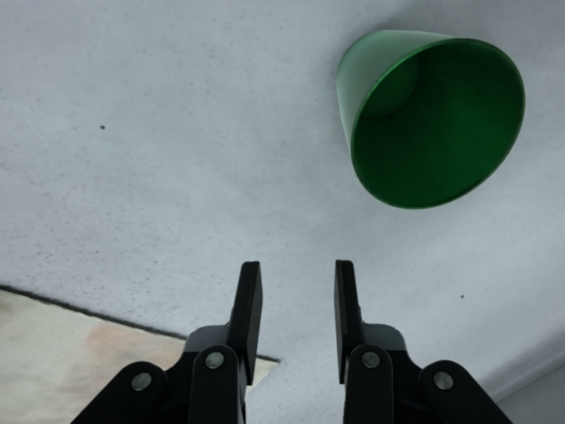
[request] Looking at this photo, what's the depth of the green cup at x=391, y=107? Roughly is fine.
[reply] 0.25 m.
[request] I need the actual distance from point x=62, y=293 to point x=563, y=311, not the on-screen one. Roughly is fine.
[reply] 0.47 m.
[request] Who is nearer to the camera, point x=455, y=307 or point x=546, y=377?
[reply] Point x=455, y=307.
[request] What's the camera's distance to point x=151, y=107? Roughly is fine.
[reply] 0.23 m.
[request] So how far away from us is point x=308, y=126 in this picture? Roughly is fine.
[reply] 0.25 m.
